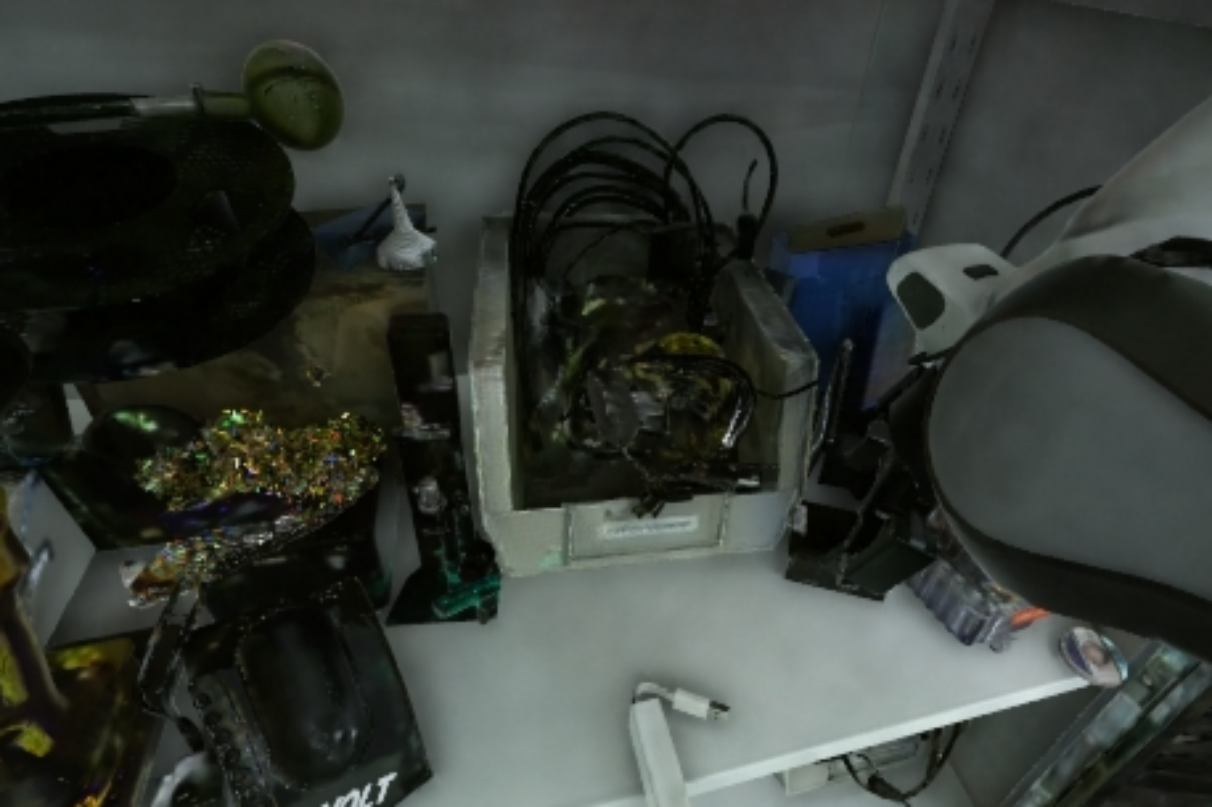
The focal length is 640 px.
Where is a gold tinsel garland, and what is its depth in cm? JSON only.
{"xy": [236, 541], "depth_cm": 33.6}
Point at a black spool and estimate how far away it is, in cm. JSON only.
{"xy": [213, 210], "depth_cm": 36.9}
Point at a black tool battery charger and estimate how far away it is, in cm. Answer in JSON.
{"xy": [284, 697], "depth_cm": 33.0}
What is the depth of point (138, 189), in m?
0.398
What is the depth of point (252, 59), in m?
0.396
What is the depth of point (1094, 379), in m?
0.153
